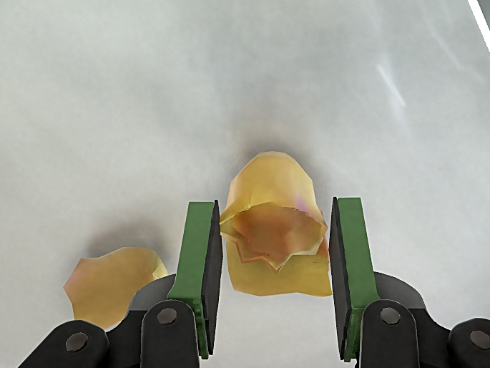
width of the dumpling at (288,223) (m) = 0.035
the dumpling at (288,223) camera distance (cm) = 13.9
